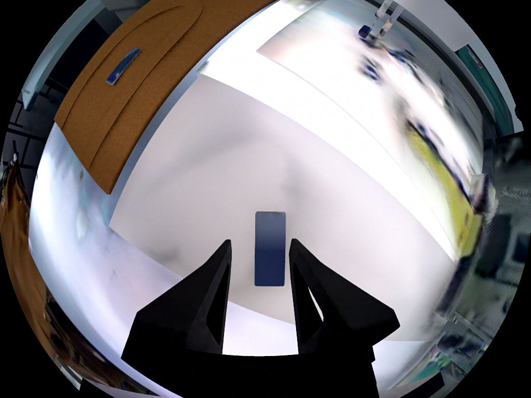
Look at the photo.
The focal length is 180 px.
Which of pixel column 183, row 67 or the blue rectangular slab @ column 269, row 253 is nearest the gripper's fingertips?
The blue rectangular slab @ column 269, row 253
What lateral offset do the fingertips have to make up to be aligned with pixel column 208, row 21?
Left by 6.1 cm
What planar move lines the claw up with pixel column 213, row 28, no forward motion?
Left by 5.3 cm, up by 18.3 cm
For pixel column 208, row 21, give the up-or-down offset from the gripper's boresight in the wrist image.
Up by 19.9 cm
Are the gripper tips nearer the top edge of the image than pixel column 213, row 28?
No
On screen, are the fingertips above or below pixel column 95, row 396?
Above
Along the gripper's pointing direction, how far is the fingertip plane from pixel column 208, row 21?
Around 14.9 cm
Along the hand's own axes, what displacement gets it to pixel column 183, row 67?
Left by 7.7 cm, up by 12.9 cm, forward by 10.9 cm
